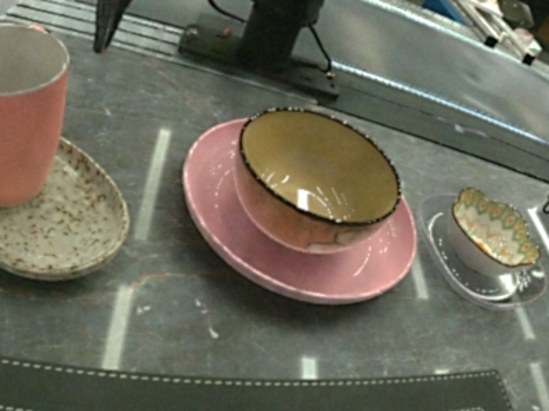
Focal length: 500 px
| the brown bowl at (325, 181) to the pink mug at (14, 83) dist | 267 millimeters. |
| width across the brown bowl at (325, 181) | 119 millimeters. |
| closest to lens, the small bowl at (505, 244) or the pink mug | The pink mug. |
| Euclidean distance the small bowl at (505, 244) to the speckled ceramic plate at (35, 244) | 417 millimeters. |
